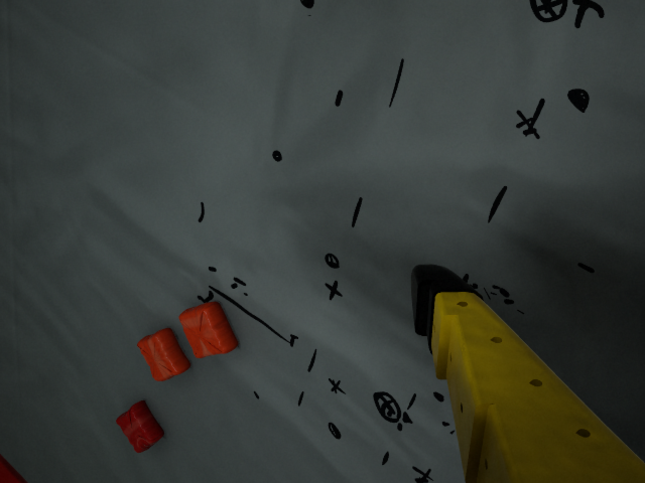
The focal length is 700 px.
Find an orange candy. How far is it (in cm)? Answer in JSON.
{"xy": [160, 346], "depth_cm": 29.5}
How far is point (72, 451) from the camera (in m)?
0.414
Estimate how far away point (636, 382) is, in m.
0.176
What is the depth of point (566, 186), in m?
0.170
